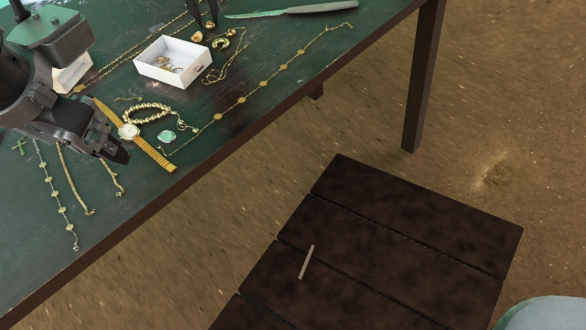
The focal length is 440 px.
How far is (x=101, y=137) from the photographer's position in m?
0.38

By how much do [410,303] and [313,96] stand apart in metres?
1.02

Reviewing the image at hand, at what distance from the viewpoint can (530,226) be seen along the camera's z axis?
1.16 m

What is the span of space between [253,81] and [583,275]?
971 mm

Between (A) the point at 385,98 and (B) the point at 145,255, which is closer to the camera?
(B) the point at 145,255

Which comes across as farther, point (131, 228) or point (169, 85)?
point (169, 85)

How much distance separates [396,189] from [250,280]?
290 millimetres

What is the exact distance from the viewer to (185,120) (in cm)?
55.4

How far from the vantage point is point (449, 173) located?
129.8 cm

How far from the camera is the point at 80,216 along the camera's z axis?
0.47 m

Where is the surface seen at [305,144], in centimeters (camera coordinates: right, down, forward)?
(4.0, -6.8, 143.0)

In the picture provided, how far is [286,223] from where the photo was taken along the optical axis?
0.73 m

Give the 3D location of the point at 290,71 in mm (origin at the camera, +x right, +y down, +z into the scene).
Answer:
(-3, -126, 595)

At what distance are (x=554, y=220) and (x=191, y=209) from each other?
3.295ft

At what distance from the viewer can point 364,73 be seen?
162.8 cm

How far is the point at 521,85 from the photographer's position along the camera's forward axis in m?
1.51

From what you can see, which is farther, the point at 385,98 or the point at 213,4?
the point at 385,98
